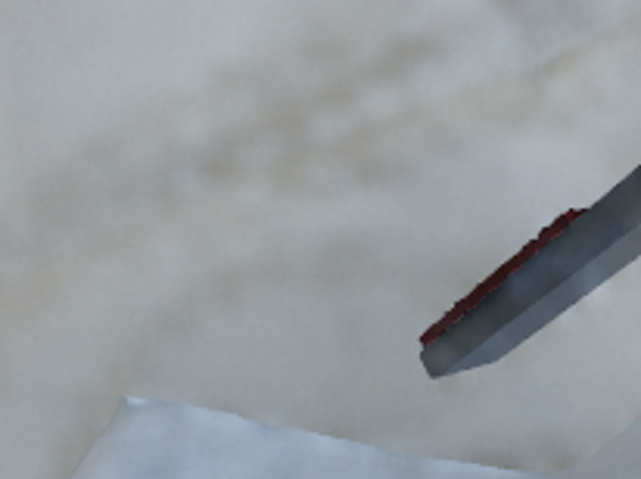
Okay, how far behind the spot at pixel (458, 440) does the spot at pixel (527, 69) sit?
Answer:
71 mm.
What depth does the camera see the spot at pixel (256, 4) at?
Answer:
459 mm.
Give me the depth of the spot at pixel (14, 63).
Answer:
459 mm.
